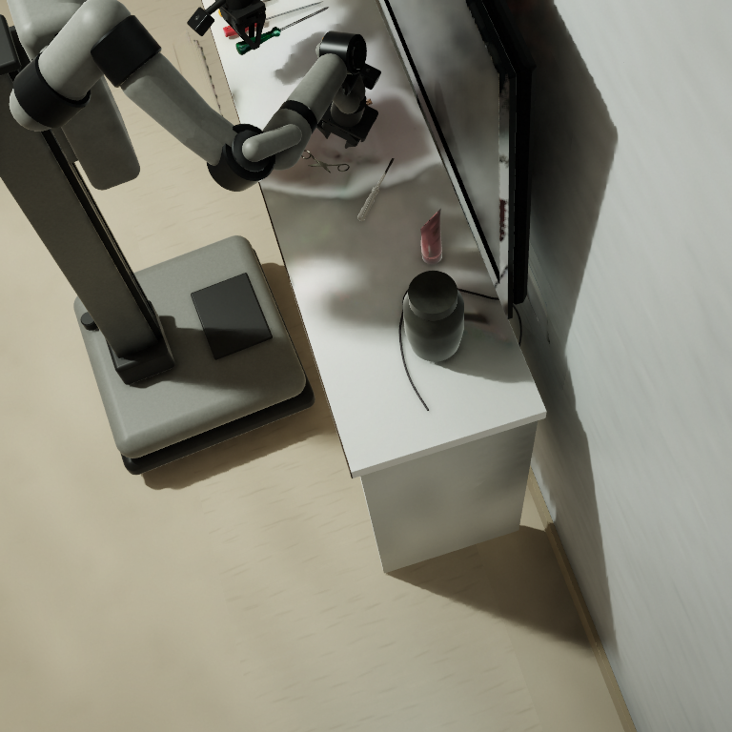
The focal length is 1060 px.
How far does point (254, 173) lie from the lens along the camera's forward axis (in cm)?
156.7

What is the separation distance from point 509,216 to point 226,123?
43.5 centimetres

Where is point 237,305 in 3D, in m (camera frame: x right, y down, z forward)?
(-0.313, -0.148, 2.592)

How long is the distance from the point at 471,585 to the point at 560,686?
0.970 feet

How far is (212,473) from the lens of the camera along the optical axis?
262.6 cm

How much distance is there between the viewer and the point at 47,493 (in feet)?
8.653

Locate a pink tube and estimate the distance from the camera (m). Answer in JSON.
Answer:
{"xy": [433, 231], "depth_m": 1.895}

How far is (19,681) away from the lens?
2.439 meters

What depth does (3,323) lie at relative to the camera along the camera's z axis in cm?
286.2

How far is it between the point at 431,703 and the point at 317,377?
85.1cm

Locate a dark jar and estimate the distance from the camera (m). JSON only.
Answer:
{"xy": [440, 323], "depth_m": 1.762}

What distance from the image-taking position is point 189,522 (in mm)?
2575

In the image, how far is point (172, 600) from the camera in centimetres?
249.4

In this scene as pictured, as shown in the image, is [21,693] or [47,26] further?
[21,693]

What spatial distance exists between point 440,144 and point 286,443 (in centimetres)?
99.3

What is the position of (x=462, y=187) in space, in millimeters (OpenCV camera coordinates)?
(170, -314, 1863)

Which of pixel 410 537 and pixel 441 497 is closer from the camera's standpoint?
pixel 441 497

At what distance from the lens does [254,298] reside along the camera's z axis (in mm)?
2597

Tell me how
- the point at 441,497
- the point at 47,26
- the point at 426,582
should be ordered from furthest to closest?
the point at 426,582
the point at 441,497
the point at 47,26
